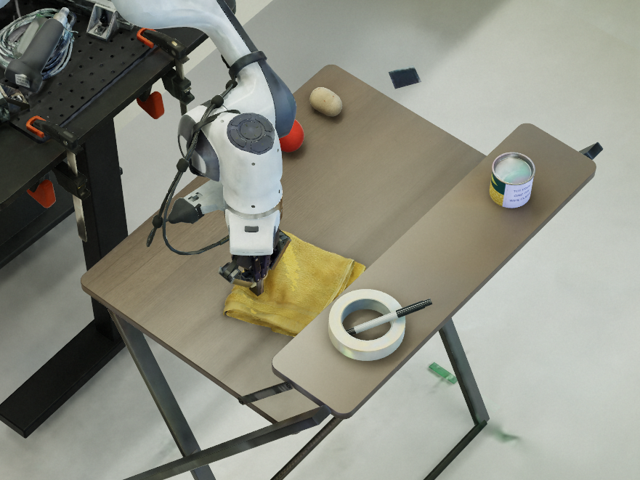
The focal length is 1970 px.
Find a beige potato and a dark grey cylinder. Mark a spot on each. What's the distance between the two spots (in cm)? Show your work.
Beige potato: at (329, 98), depth: about 329.5 cm
Dark grey cylinder: at (30, 70), depth: about 321.7 cm
Offset in the image plane: about 49.1 cm
Depth offset = 329.5 - 321.7 = 7.8 cm
Total distance = sqrt(offset in the image plane^2 + depth offset^2) = sqrt(49.1^2 + 7.8^2) = 49.7 cm
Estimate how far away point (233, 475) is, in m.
3.740
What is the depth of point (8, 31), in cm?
331.4
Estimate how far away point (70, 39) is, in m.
3.308
